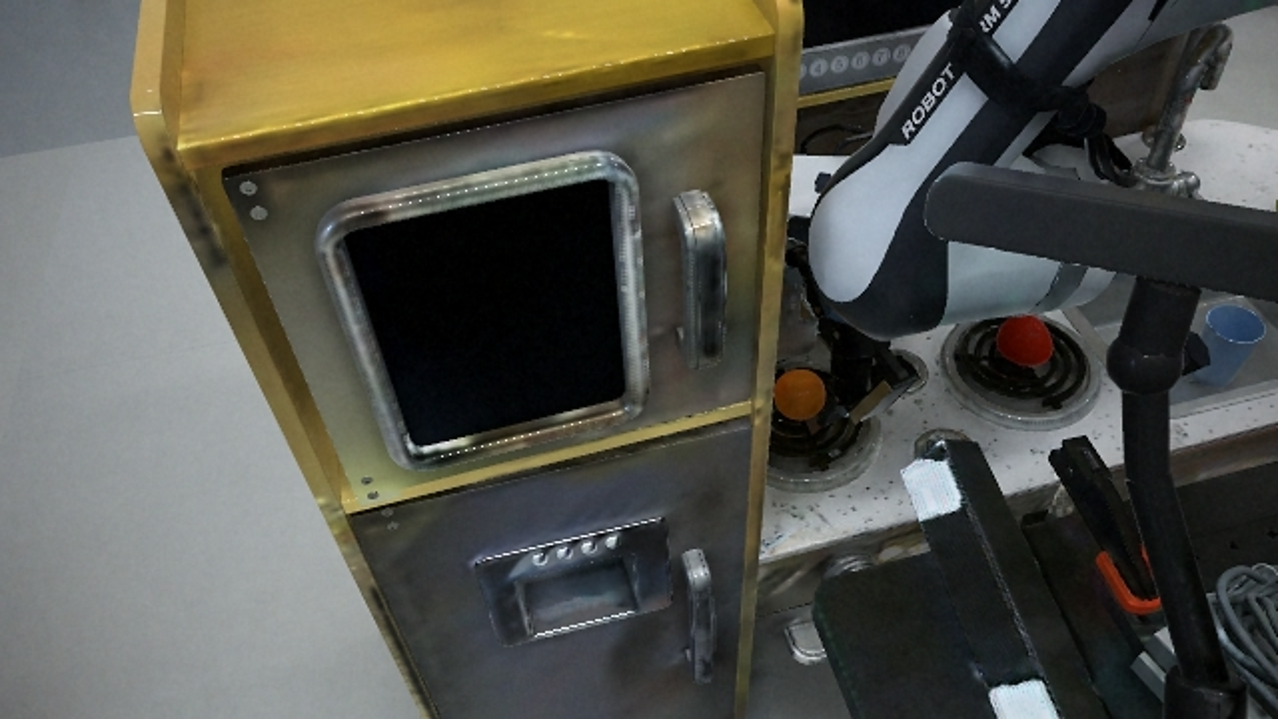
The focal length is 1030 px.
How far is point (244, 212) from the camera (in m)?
0.455
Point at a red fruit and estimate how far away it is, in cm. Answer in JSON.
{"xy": [1031, 336], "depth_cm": 85.9}
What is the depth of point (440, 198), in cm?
46.4
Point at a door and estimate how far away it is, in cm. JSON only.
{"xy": [428, 270], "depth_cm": 50.5}
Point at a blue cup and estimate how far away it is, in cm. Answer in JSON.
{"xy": [1247, 330], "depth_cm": 94.7}
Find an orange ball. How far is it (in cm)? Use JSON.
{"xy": [807, 402], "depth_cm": 83.3}
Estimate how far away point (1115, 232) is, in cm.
35.9
